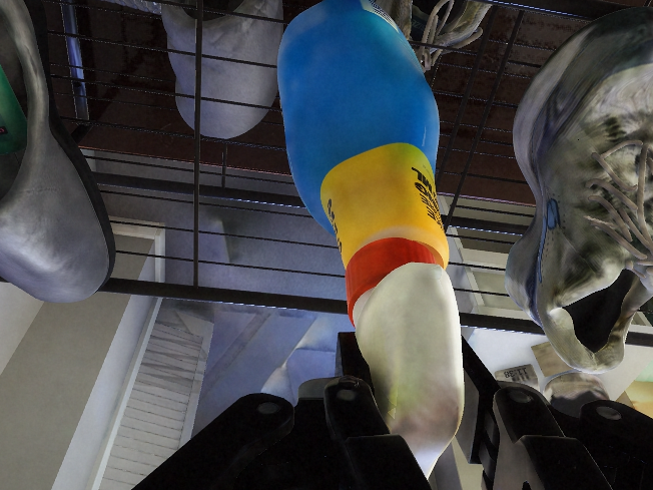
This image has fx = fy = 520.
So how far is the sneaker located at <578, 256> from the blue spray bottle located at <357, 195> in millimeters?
220

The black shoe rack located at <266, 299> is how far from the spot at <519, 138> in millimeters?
256

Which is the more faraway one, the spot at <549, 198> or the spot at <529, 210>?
spot at <529, 210>

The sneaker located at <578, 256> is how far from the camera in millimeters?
351

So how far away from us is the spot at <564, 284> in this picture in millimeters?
362

